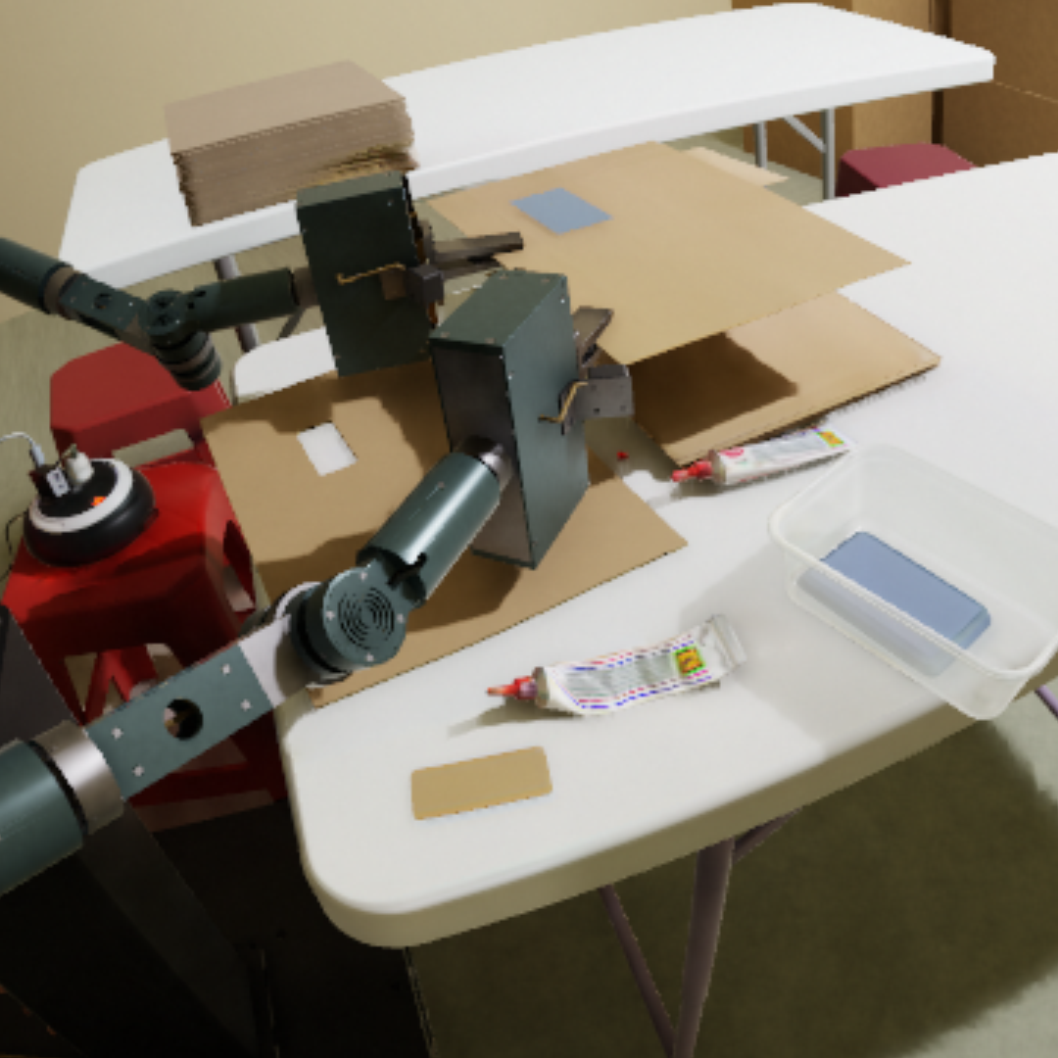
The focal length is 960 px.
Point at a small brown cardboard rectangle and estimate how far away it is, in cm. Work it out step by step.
Position in the image: (489, 774)
Opposite edges: (411, 796), (549, 769)
Span in pixels = sqrt((549 - 411)^2 + (796 - 769)^2) = 141 px
Actual span ≈ 7.1 cm
Depth = focal length * actual span / span in pixels = 960 * 7.1 / 141 = 48.3 cm
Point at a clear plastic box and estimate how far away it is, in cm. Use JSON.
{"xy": [971, 542], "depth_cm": 49.4}
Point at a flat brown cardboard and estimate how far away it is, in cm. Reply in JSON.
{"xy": [695, 260], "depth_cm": 67.0}
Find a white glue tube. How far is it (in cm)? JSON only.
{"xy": [709, 648], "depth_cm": 49.9}
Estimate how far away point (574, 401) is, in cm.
55.2
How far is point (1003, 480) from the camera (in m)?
0.56
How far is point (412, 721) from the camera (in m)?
0.51
